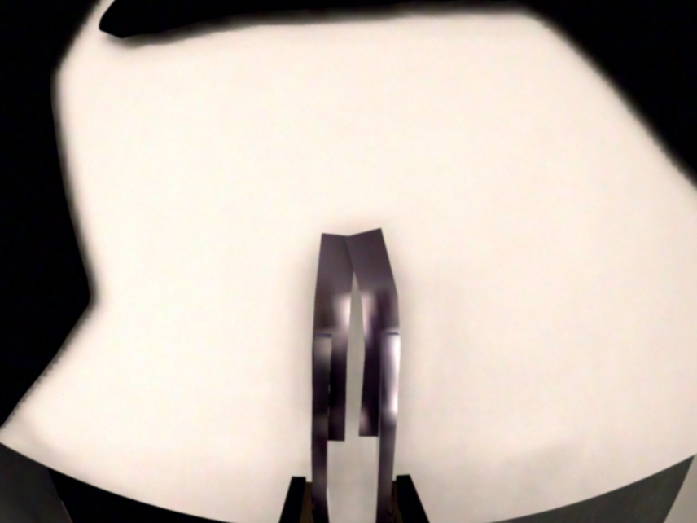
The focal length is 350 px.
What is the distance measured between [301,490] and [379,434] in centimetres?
2.7

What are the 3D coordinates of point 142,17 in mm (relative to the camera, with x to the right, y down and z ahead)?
(-82, -99, 101)

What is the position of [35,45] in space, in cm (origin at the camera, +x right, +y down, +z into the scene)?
(-14.4, -10.1, 9.5)

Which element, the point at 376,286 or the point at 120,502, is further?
the point at 120,502

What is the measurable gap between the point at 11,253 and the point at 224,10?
5.04 inches

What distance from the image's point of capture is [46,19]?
0.307ft

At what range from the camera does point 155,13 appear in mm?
101

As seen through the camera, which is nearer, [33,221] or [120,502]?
[33,221]

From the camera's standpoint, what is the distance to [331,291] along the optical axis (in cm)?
8.7

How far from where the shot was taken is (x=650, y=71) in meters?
0.104

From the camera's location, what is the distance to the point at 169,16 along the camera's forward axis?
0.335ft

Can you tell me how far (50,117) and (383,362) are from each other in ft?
0.533

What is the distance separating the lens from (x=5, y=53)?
9.0cm

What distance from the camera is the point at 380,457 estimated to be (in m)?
0.083

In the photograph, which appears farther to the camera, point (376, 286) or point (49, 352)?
point (49, 352)

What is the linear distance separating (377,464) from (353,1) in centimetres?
15.3

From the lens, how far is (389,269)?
0.086 m
